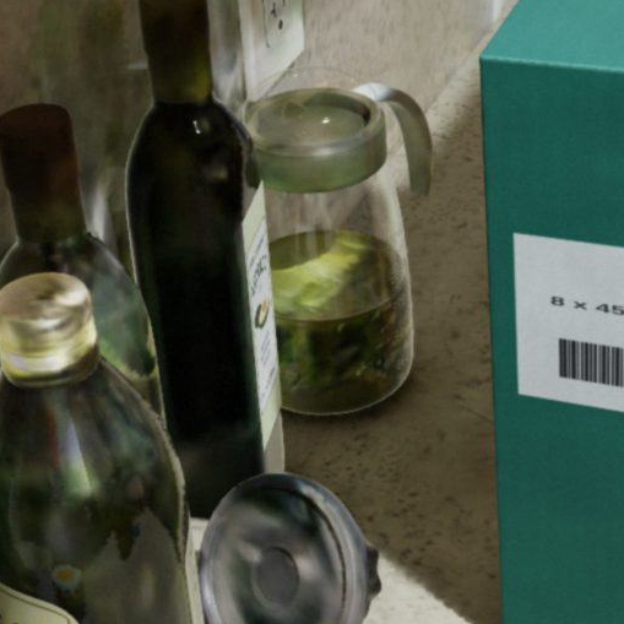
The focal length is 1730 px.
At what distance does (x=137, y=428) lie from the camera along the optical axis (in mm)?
605

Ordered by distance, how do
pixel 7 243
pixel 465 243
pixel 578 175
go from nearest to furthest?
1. pixel 578 175
2. pixel 7 243
3. pixel 465 243

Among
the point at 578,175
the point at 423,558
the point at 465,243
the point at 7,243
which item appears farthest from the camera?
the point at 465,243

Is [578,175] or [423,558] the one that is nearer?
[578,175]

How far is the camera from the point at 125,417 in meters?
0.60

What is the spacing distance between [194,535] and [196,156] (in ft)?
0.68

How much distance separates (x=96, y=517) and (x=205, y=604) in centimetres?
20.8

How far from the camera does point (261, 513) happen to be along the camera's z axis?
30.51 inches

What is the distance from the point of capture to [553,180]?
0.65 m

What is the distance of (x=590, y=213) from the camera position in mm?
647

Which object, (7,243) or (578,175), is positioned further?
(7,243)

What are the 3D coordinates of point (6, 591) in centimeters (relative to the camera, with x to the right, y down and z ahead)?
(-10.9, 10.0, 61.4)

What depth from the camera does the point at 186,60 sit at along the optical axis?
0.75m

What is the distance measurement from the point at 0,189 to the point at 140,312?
0.09m

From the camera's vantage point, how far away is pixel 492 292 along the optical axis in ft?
2.24

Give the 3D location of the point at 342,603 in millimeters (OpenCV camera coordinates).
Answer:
(13, 125, 743)

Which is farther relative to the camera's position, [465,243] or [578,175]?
[465,243]

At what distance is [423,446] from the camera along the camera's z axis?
0.91 m

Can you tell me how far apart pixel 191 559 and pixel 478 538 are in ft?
0.79

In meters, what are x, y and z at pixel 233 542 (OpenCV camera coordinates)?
(-0.036, 0.105, 0.784)

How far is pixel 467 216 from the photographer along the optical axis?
1113 mm

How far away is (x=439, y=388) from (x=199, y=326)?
0.650 feet

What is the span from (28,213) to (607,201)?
0.22 m
